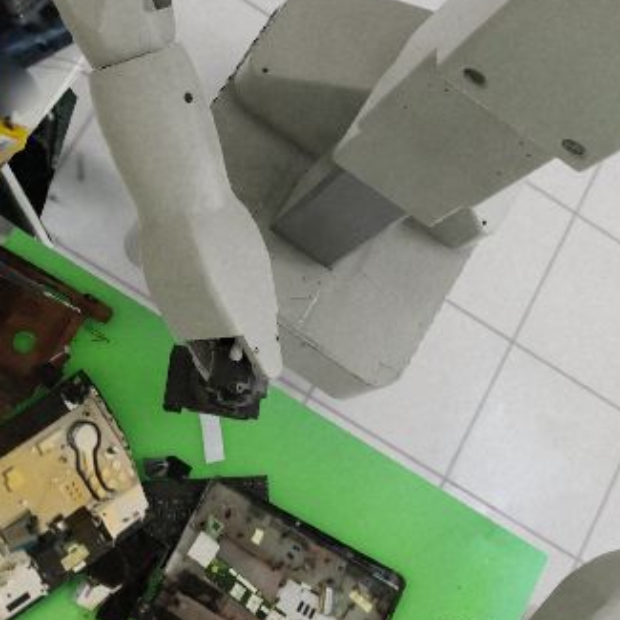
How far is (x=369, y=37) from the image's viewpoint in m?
2.099

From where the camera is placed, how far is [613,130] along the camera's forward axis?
127.5 cm

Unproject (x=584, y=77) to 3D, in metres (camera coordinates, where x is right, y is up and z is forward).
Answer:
(0.245, 0.208, 1.223)

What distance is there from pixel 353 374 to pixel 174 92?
1021 millimetres

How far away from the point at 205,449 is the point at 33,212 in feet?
2.288

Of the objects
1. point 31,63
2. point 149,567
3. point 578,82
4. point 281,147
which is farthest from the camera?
point 281,147

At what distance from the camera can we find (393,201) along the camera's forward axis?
1814 millimetres

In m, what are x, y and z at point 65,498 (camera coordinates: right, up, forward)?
(-0.275, -0.213, 1.535)

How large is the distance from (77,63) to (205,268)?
0.729 m

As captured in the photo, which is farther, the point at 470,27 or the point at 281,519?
the point at 281,519

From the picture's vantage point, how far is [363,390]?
2.249m

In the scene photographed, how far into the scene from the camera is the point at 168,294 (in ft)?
4.286

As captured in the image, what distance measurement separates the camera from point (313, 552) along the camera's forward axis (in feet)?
5.297

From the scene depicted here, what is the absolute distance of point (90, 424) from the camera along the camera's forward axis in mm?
1555

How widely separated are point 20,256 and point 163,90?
0.418 m

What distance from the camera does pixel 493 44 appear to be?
1.254 m

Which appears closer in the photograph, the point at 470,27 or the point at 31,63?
the point at 470,27
